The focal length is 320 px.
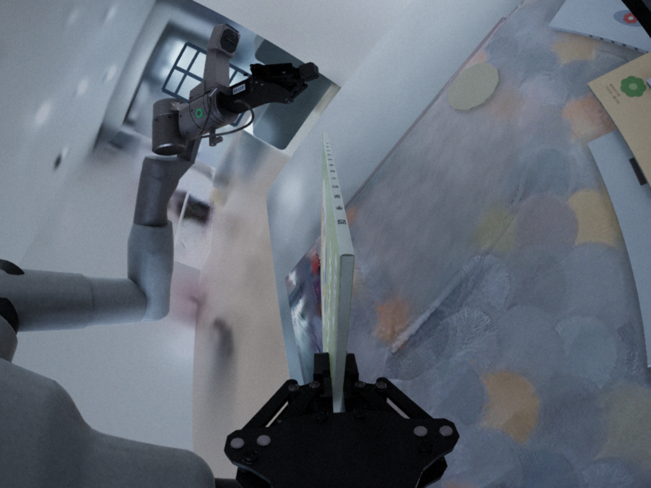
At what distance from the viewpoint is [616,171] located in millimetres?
163

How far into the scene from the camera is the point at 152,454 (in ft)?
0.82

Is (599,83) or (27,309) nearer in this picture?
(599,83)

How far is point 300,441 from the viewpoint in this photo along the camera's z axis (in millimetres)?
106

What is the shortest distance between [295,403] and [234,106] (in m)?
0.41

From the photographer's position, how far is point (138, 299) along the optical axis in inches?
19.39

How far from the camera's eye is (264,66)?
1.167 feet

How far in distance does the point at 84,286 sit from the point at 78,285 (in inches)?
0.41

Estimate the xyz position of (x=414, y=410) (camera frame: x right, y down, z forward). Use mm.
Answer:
(38, 72, 124)

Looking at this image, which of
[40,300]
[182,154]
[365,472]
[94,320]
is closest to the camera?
[365,472]

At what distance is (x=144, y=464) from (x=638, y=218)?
0.46 metres

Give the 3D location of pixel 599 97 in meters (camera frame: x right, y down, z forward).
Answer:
(0.211, -0.113, 0.168)

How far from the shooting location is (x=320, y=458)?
0.323ft

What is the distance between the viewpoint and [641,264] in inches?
5.29

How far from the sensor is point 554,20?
23.5 cm

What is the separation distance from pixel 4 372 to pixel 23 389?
0.092ft

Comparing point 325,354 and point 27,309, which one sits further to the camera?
point 27,309
